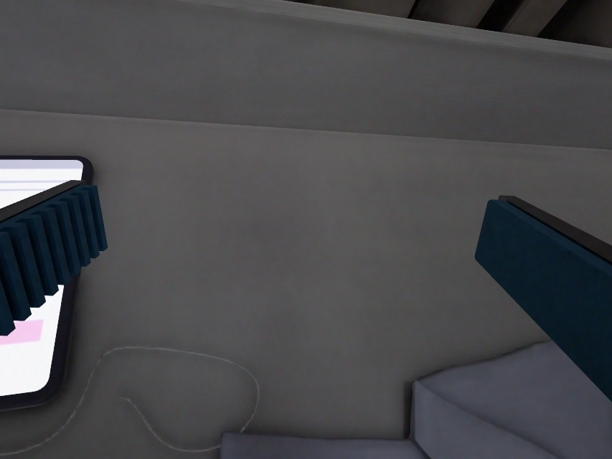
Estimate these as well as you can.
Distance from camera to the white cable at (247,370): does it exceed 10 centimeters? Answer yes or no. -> Yes
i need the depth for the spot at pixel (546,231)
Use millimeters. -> 69 millimeters
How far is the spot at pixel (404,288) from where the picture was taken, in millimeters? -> 253 millimeters
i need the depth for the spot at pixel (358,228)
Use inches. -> 10.7 inches
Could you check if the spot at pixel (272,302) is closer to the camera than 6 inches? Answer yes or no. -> No
